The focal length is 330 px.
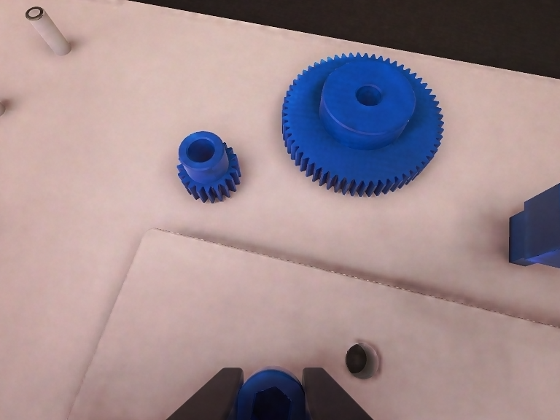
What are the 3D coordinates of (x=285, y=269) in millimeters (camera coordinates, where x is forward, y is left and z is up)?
(102, -2, -18)

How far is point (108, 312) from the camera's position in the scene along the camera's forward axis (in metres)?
0.11

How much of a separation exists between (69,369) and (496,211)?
0.16 m

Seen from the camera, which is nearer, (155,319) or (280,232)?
(155,319)

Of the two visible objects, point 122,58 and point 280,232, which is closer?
point 280,232

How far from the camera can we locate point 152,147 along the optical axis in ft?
0.44

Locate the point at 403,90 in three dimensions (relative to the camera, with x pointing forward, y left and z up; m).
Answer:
(0.117, -0.045, 0.043)

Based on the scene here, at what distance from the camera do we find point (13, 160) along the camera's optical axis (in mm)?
131

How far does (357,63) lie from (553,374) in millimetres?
115

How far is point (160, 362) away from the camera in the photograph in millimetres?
92

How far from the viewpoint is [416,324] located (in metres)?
0.10

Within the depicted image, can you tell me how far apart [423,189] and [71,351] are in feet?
0.44

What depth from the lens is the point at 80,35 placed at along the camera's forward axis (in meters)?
0.16

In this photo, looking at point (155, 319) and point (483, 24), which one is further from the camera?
point (483, 24)

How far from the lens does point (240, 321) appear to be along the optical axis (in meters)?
0.10

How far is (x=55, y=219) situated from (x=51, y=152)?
3.0cm

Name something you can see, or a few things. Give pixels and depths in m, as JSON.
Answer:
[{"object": "small blue gear", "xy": [208, 157], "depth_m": 0.123}, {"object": "blue block", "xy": [557, 238], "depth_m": 0.094}, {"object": "blue round disc", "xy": [369, 109], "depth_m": 0.114}]

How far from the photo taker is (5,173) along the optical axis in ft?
0.42
